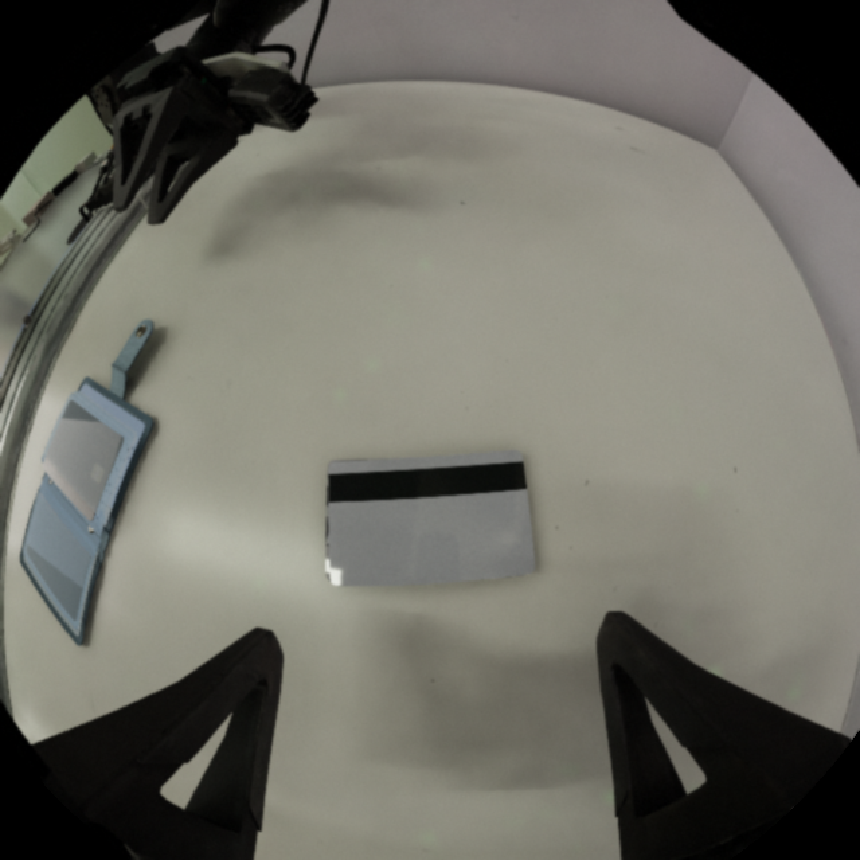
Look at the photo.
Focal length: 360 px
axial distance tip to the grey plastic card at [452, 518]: 65 millimetres
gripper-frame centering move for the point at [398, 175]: 23 millimetres left, 199 millimetres up
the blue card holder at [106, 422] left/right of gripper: left
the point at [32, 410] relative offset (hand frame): 365 millimetres left, 43 millimetres up, 123 millimetres forward
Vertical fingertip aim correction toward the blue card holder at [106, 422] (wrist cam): up
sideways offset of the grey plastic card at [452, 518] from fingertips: 9 millimetres right
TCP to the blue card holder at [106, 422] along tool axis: 88 millimetres
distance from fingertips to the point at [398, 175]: 302 millimetres
